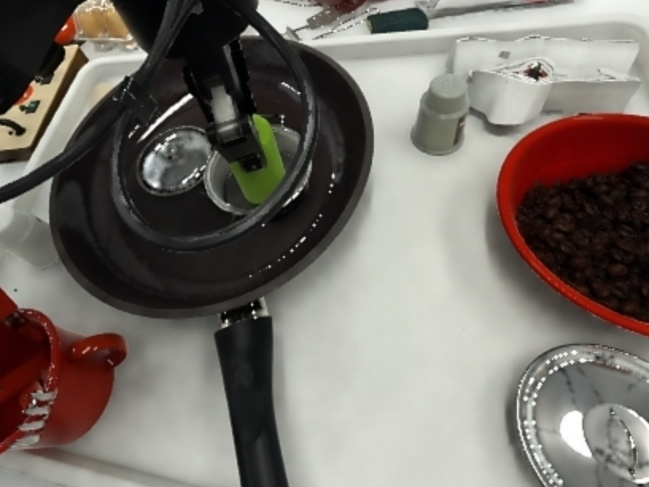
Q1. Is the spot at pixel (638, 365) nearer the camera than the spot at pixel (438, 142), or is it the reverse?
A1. the spot at pixel (638, 365)

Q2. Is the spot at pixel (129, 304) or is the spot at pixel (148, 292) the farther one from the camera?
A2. the spot at pixel (148, 292)

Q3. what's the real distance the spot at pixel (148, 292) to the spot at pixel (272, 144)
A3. 6.7 inches

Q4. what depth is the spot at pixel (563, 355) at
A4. 11.0 inches

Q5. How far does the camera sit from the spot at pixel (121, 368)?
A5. 12.6 inches

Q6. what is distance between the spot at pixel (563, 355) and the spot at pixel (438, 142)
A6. 7.2 inches

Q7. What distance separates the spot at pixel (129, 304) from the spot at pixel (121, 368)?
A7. 2.9 inches

